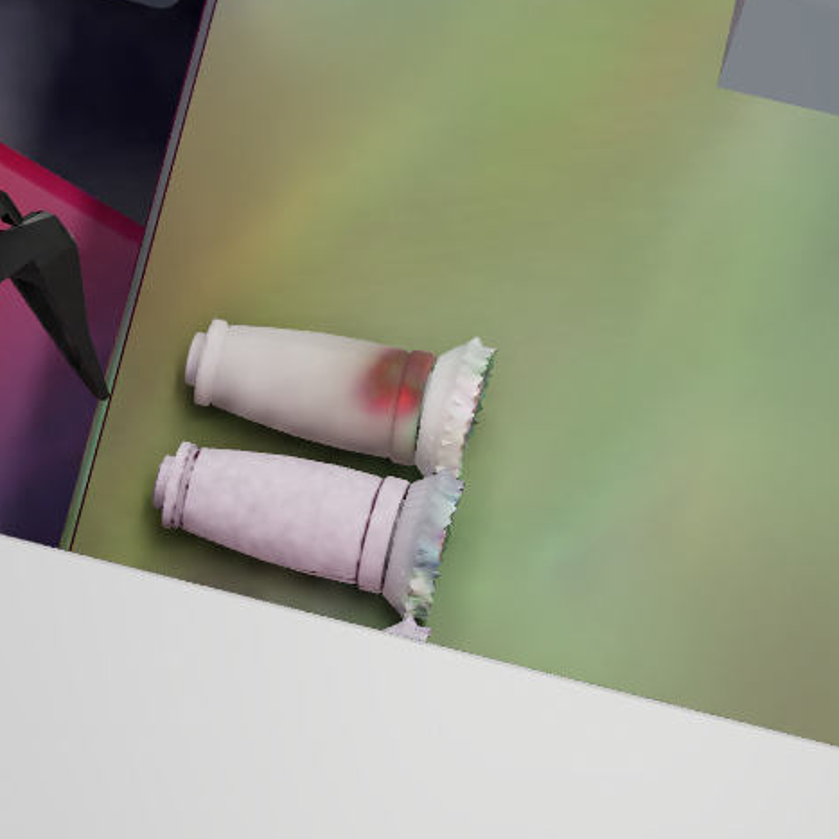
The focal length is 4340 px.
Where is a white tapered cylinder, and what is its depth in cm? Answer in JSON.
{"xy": [345, 385], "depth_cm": 184.9}
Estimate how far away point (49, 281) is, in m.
1.760
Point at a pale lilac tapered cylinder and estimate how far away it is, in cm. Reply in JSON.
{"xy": [275, 518], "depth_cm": 182.5}
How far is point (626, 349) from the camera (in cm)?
191.7
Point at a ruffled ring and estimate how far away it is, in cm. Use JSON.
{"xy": [403, 561], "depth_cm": 181.3}
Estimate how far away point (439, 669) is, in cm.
135.4
